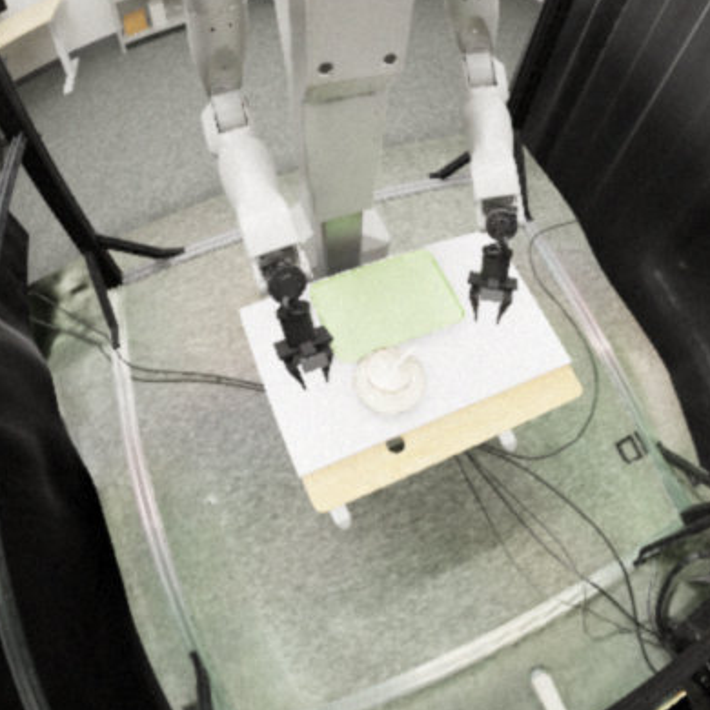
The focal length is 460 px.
- Has pixel (x=605, y=496) got more than 70 centimeters of space between it and the camera? Reply YES or NO.
- YES
- Is the green tray @ (x=344, y=301) in front of pixel (x=670, y=239), as seen from the camera? Reply YES or NO.
- YES
- quick check: pixel (x=144, y=223) or pixel (x=403, y=618) closer to cam?
- pixel (x=403, y=618)
- How far into the scene is pixel (x=141, y=512), counting from the camera (centimeters)?
- 160 centimeters
- Range to pixel (x=392, y=277) (centimeters)?
- 130 centimeters
- Depth reading at pixel (x=432, y=450) (centimeters)?
- 111 centimeters
